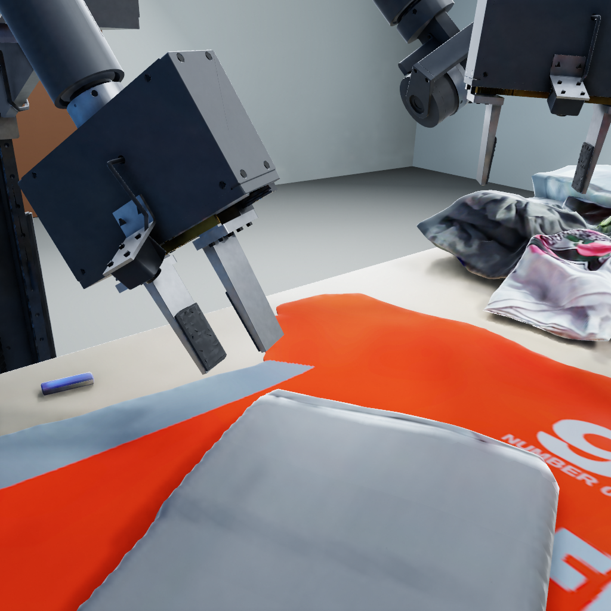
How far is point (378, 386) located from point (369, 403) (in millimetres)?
25

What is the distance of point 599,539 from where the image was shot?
31.6cm

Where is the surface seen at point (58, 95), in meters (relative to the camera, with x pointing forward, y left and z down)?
(0.338, 0.145, -0.123)

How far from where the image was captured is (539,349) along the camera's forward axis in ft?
1.747

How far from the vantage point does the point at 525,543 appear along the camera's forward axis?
0.931ft

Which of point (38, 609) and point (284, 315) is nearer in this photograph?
point (38, 609)

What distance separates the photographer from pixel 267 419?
1.216ft

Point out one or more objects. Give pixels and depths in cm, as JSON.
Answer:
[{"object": "small blue block", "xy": [62, 382], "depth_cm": 44.6}, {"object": "white garment", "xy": [573, 284], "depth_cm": 57.7}]

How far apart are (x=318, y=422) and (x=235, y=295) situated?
99 millimetres

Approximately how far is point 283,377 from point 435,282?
291mm

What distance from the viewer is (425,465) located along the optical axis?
333mm

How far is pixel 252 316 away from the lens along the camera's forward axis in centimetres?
35.8

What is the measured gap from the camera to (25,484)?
1.128 feet

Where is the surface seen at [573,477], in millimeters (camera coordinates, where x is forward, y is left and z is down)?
(363, -169, 108)

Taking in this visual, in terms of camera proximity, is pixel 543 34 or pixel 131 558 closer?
pixel 131 558

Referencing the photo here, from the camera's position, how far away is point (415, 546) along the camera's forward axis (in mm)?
277

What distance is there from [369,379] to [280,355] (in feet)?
0.271

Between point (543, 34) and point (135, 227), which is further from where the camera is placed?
point (543, 34)
